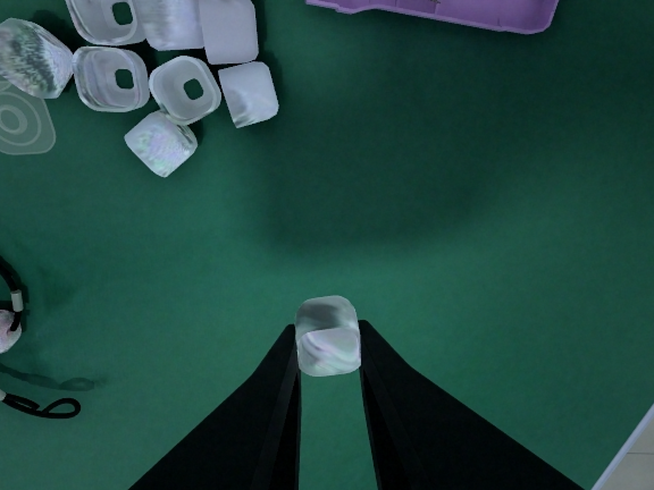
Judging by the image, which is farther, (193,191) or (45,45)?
(193,191)

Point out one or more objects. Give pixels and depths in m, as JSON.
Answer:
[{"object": "white tail cap", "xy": [181, 110], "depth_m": 0.137}]

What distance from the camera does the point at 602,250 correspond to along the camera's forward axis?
19.1 cm

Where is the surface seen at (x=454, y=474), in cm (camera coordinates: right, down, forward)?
(1.7, 3.0, 4.9)

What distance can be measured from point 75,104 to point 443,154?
148mm

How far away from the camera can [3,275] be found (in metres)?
0.158

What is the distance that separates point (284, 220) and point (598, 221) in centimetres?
15.3

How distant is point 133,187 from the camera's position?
0.499 ft

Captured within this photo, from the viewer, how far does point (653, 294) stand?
208 mm

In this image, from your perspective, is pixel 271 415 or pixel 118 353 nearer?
pixel 271 415

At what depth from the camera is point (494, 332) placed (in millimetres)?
208

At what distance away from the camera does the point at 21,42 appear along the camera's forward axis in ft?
0.361

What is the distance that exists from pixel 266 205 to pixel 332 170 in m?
0.033

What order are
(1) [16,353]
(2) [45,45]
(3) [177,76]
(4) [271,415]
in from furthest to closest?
(1) [16,353] > (3) [177,76] > (2) [45,45] > (4) [271,415]

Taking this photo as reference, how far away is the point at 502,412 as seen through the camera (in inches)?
9.39

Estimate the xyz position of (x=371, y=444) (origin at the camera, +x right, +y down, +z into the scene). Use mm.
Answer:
(12, 53, 99)

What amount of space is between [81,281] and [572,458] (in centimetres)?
33.5

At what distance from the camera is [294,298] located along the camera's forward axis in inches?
7.27
